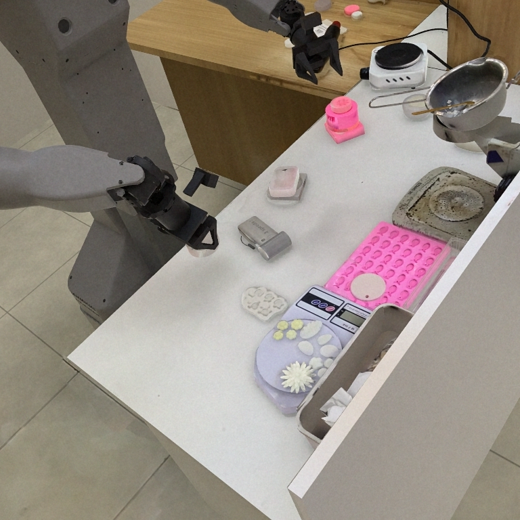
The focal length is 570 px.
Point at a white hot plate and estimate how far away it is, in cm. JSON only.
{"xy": [390, 61], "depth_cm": 142.6}
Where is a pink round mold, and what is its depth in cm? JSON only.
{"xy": [340, 120], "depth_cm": 131.3}
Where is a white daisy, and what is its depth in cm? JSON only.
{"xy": [296, 381], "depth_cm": 88.6}
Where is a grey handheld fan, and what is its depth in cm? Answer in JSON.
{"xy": [268, 235], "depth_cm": 115.9}
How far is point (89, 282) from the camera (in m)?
1.759
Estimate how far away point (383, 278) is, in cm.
103.7
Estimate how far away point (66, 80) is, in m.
1.151
